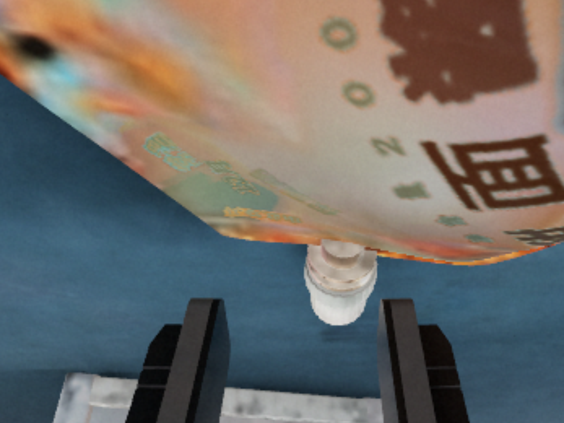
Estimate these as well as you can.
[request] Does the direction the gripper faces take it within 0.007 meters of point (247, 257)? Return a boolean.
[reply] False
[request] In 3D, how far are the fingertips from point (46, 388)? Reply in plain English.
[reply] Around 0.17 meters to point (46, 388).
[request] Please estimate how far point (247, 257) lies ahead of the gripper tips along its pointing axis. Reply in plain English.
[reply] 0.03 meters forward.
